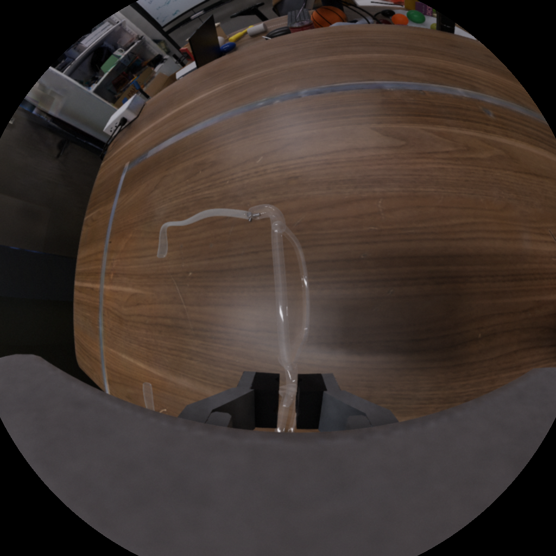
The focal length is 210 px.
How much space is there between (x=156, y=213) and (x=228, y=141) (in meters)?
0.139

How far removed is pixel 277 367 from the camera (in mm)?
176

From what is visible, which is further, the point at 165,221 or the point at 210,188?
the point at 165,221

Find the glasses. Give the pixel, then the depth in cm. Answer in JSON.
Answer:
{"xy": [287, 271], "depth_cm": 7.9}

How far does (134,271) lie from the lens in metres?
0.262

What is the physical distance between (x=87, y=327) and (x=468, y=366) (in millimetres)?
614

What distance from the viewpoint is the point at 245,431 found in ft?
0.111

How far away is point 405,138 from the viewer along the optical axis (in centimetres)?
15.2

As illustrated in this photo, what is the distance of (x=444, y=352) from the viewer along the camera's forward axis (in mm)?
128

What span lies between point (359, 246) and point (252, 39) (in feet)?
3.237

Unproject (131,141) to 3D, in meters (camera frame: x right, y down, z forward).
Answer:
(-0.339, -0.315, 0.344)

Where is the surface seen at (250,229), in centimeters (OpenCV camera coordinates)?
(-2.6, -4.6, 19.9)

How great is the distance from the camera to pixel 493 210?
118mm

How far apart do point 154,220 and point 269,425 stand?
0.288 meters

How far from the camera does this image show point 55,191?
818 millimetres

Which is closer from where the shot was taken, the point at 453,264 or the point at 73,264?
the point at 453,264

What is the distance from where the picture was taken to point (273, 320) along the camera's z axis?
0.182m

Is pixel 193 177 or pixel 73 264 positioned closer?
pixel 193 177
